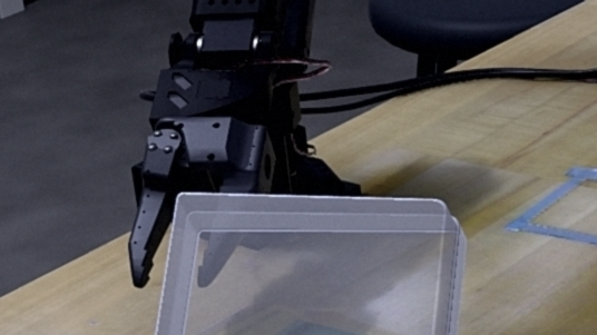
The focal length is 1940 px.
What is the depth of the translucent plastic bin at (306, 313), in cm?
98.6
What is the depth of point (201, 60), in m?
1.139
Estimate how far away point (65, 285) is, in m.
1.204
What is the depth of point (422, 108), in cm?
141.0
